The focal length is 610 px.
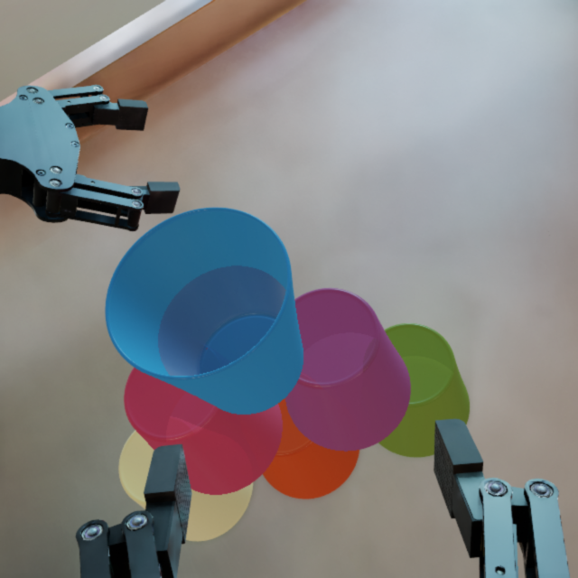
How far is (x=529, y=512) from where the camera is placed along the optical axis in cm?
13.8

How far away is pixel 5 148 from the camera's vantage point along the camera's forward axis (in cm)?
32.2

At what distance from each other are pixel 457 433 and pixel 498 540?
0.036m

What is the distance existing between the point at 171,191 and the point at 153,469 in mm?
219

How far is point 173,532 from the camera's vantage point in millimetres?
148

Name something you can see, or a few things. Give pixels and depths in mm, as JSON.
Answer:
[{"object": "purple plastic cup", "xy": [343, 344], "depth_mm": 306}, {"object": "blue plastic cup", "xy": [228, 320], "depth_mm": 278}]

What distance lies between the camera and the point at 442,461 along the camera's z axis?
163mm

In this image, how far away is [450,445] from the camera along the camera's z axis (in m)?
0.159

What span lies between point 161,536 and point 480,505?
75 millimetres

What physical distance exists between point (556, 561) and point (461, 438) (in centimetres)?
4.1

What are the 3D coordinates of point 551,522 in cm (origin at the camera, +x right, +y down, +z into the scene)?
(5.8, 5.1, 13.4)

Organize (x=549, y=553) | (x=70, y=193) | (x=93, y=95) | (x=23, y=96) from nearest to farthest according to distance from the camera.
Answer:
1. (x=549, y=553)
2. (x=70, y=193)
3. (x=23, y=96)
4. (x=93, y=95)

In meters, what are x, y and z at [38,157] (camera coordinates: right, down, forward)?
(-0.134, -0.070, 0.326)

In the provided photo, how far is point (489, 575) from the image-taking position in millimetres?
123

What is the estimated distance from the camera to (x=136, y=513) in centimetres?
14.6

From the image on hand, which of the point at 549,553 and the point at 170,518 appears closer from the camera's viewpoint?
the point at 549,553

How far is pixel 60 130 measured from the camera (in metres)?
0.346

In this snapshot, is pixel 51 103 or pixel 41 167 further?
pixel 51 103
